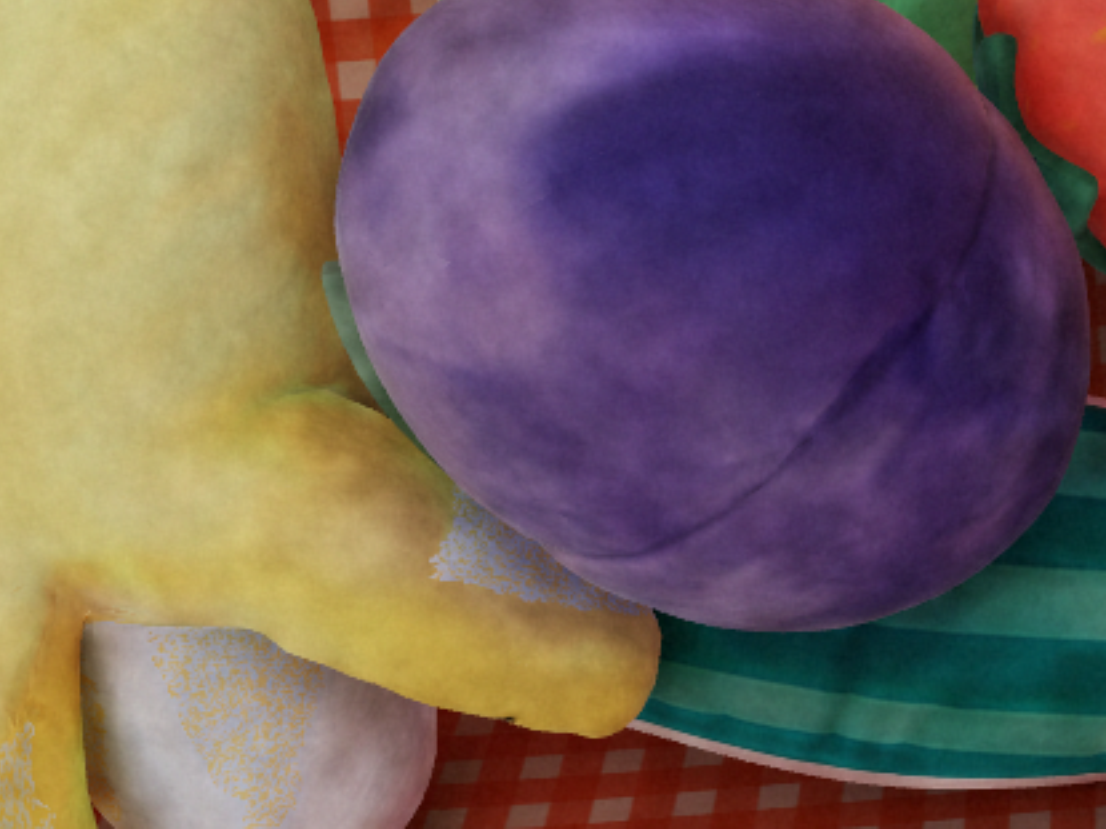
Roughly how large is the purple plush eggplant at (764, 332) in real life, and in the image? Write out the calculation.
Actual size ≈ 8.0 cm
Opposite edges: (434, 2), (991, 559)
Size in pixels = √((991 − 434)² + (559 − 2)²) = 788 px
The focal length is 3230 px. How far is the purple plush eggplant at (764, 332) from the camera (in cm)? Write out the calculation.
Distance = focal length × actual size / size in pixels = 3230 × 8.0 / 788 = 32.8 cm
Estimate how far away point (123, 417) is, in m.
0.34
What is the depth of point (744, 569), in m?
0.32
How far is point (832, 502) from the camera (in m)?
0.31
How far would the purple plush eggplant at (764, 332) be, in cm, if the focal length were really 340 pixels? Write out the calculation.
Distance = focal length × actual size / size in pixels = 340 × 8.0 / 788 = 3.5 cm
